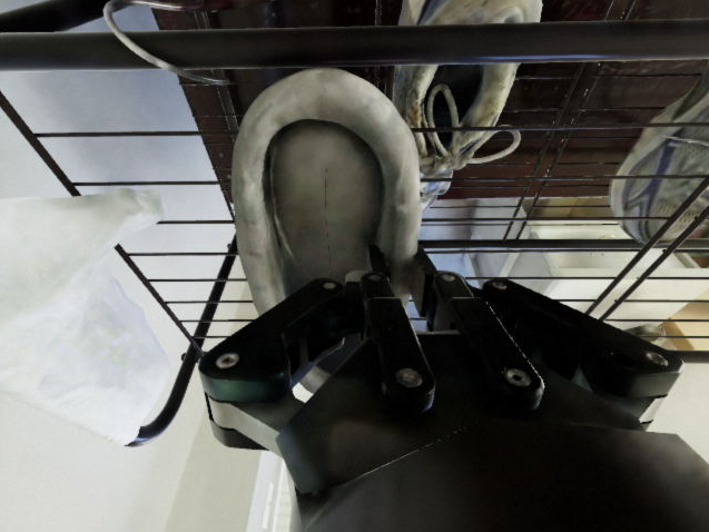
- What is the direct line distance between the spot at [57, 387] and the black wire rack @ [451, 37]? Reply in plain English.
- The estimated distance from the black wire rack @ [451, 37] to the spot at [57, 387] is 10.6 inches.
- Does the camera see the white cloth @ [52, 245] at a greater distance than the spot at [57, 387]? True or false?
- False.
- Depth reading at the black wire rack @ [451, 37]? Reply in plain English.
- The distance from the camera to the black wire rack @ [451, 37] is 5.1 inches.
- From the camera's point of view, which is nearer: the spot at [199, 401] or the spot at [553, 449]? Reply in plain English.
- Of the spot at [199, 401] and the spot at [553, 449], the one in front from the camera's view is the spot at [553, 449].
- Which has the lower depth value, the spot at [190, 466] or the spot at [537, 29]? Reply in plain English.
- Between the spot at [537, 29] and the spot at [190, 466], the nearer to the camera turns out to be the spot at [537, 29].
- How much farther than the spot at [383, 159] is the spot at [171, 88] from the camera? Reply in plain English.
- The spot at [171, 88] is farther from the camera than the spot at [383, 159] by 27.7 inches.
